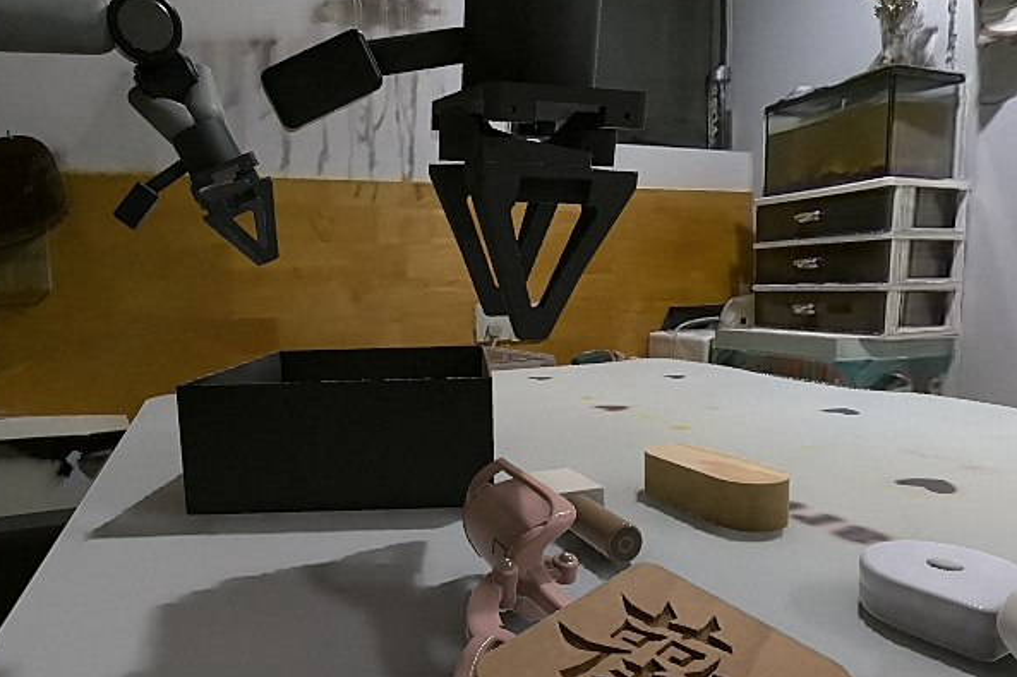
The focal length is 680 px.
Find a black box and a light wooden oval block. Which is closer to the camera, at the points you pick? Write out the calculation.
Black box: at (336, 424), depth ~ 35.4 cm
Light wooden oval block: at (753, 484), depth ~ 31.1 cm
Comparison: 31.1 < 35.4
Answer: light wooden oval block
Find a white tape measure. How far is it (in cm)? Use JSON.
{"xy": [920, 599], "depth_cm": 21.7}
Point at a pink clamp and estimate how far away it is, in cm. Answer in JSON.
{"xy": [530, 508], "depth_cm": 24.1}
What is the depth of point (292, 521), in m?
0.35
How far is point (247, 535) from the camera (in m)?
0.33
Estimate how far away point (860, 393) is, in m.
0.67
